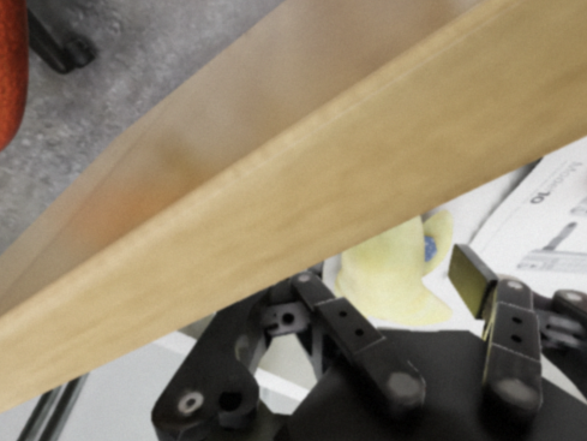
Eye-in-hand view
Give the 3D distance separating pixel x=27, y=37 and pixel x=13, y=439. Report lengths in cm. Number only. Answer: 54.0
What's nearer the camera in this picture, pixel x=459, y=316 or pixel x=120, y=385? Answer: pixel x=459, y=316
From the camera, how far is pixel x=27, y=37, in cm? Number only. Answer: 40.5
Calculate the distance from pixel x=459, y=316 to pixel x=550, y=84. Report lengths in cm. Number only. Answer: 32.9
